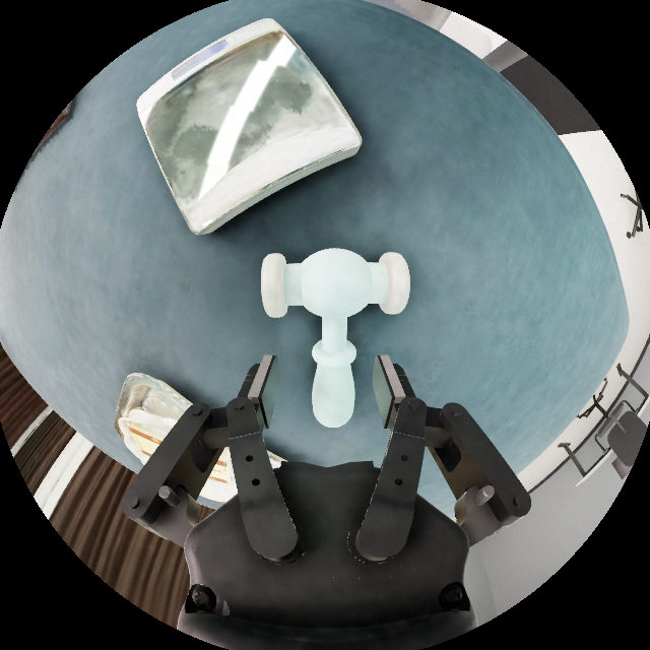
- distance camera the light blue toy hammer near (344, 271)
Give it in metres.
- 0.102 m
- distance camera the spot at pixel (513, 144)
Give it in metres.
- 0.090 m
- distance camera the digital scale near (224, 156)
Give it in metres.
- 0.090 m
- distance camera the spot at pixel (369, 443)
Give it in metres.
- 0.207 m
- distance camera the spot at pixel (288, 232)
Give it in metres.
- 0.125 m
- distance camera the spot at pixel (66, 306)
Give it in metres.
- 0.140 m
